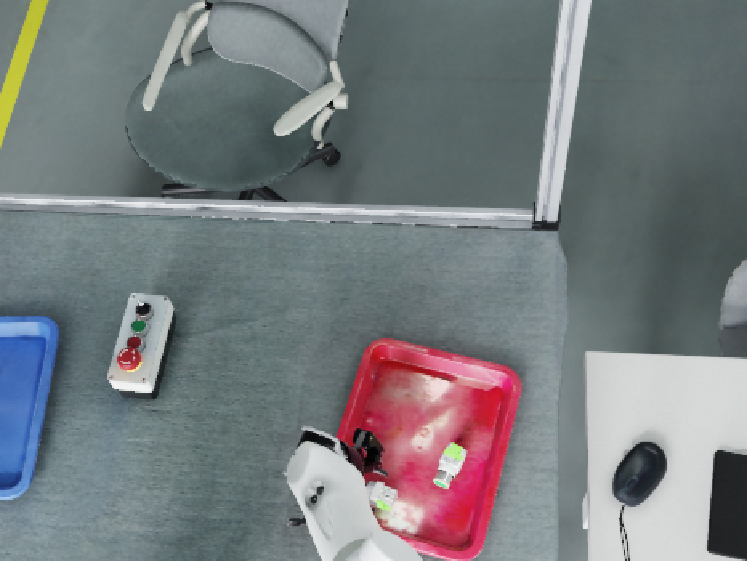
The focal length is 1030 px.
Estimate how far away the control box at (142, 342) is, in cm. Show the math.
Physical span ≈ 17.1 cm
Edge pixels: (129, 397), (155, 295)
Span in the image = √((155 − 129)² + (397 − 295)²) = 105 px
Distance from the camera = focal length × physical span / span in the image = 1030 × 17.1 / 105 = 167.7 cm
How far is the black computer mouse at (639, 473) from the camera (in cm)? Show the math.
Physical span ≈ 11.3 cm
Edge pixels: (620, 502), (658, 445)
Span in the image = √((658 − 620)² + (502 − 445)²) = 69 px
Distance from the camera = focal length × physical span / span in the image = 1030 × 11.3 / 69 = 168.7 cm
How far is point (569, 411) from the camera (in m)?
2.386
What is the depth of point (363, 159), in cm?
280.3
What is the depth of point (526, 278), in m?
1.735
